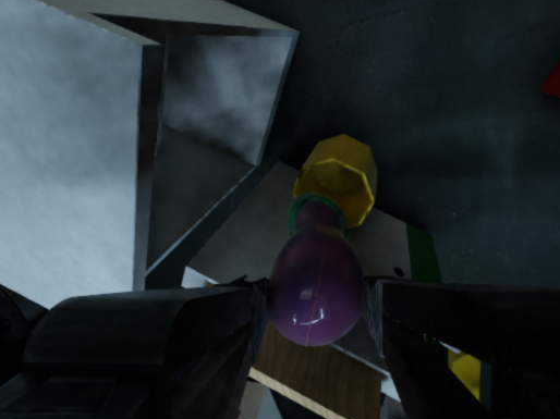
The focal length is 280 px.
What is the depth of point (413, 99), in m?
0.20
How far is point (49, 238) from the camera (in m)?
0.09
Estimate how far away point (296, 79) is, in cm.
21.8
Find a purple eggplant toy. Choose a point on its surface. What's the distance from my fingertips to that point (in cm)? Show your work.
Where the fingertips would meet: pixel (315, 286), depth ~ 11.7 cm
Purple eggplant toy: pixel (324, 293), depth ~ 9.1 cm
Forward = object depth - fingertip depth = 9.1 - 11.7 = -2.6 cm
Right of the fingertips ~ 0.2 cm
Down from the fingertips ~ -0.8 cm
Distance = sqrt(forward**2 + right**2 + down**2) = sqrt((-2.6)**2 + 0.2**2 + (-0.8)**2) = 2.7 cm
